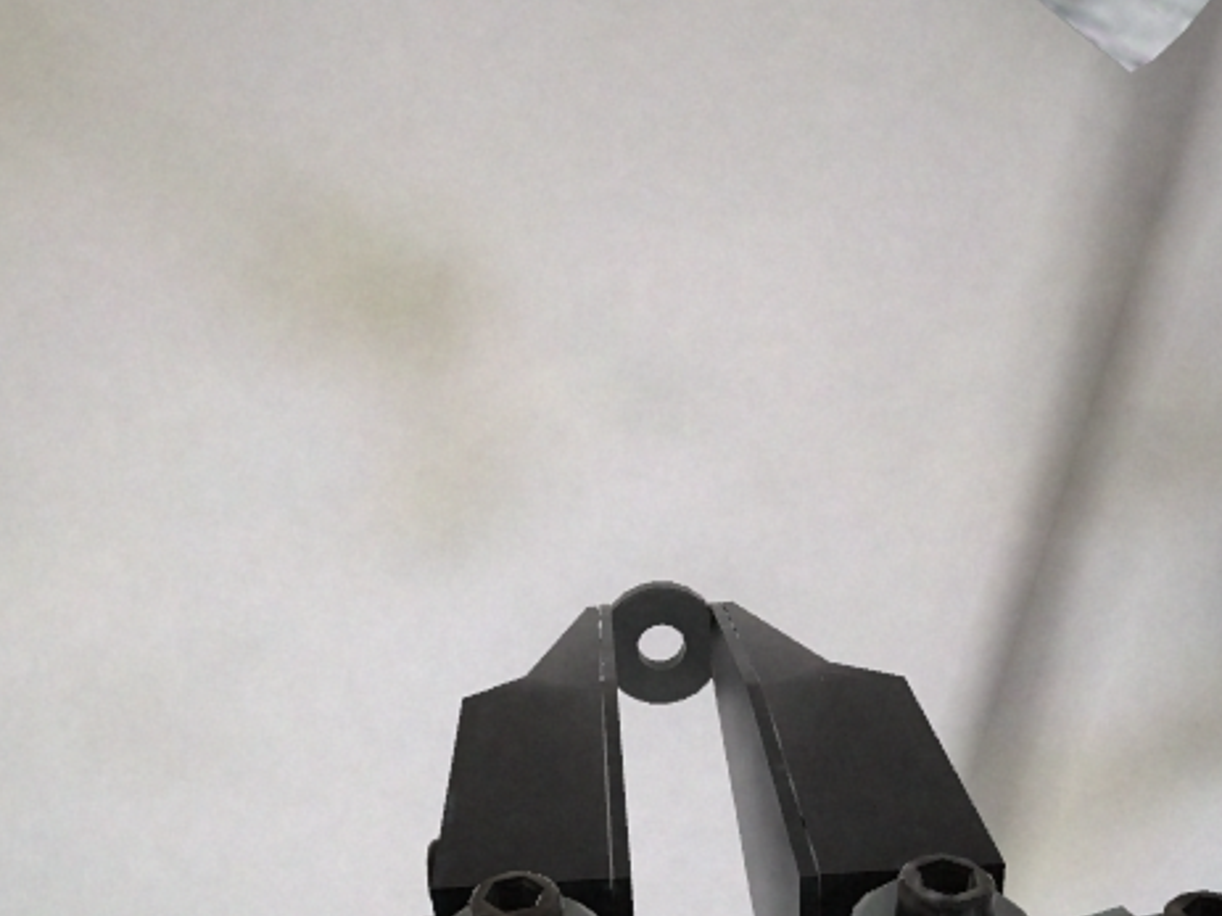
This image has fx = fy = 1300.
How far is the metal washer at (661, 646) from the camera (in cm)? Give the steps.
Physical size ≈ 1.3 cm
Endpoints: (658, 581), (664, 704)
Apparent size = √((664 − 658)² + (704 − 581)²) = 123 px
Distance = focal length × physical size / apparent size = 1300 × 1.3 / 123 = 13.7 cm
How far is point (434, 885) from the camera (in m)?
0.08
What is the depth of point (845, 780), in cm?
8.8
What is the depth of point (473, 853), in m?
0.08
